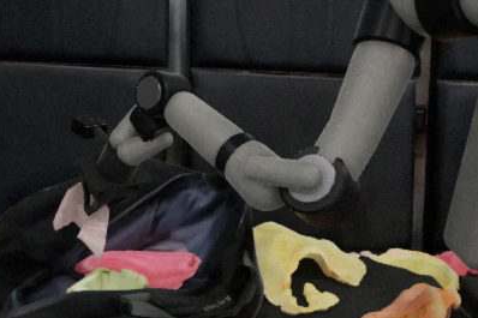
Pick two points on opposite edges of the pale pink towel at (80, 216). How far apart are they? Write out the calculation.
Real span ≈ 8.8 cm
Opposite edges: (62, 201), (105, 237)
Span in pixels = √((105 - 62)² + (237 - 201)²) = 56 px
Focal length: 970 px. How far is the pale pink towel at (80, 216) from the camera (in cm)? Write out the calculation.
Distance = focal length × real span / span in pixels = 970 × 8.8 / 56 = 152.4 cm
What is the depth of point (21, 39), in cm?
174.0
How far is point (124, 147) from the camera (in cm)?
139.7
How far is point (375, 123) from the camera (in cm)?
118.7
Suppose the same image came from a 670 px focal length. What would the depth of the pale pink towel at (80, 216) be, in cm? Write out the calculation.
Distance = focal length × real span / span in pixels = 670 × 8.8 / 56 = 105.3 cm
